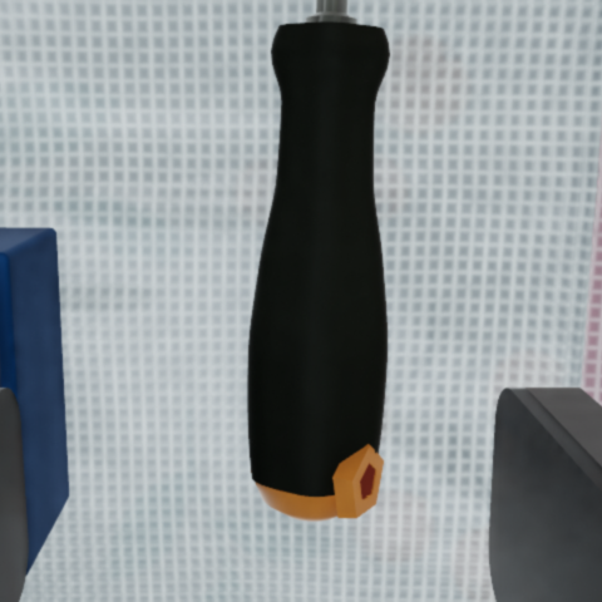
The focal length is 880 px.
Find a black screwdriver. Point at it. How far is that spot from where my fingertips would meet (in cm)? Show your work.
Where the fingertips would meet: at (256, 501), depth ~ 8.4 cm
Black screwdriver: at (319, 406), depth ~ 16.8 cm
Forward = object depth - fingertip depth = 16.8 - 8.4 = 8.4 cm
Right of the fingertips ~ 1.0 cm
Down from the fingertips ~ 0.1 cm
Straight-line distance = sqrt(forward**2 + right**2 + down**2) = sqrt(8.4**2 + 1.0**2 + 0.1**2) = 8.5 cm
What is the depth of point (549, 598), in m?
0.070
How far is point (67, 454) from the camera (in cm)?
20.0
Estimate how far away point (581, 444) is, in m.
0.068
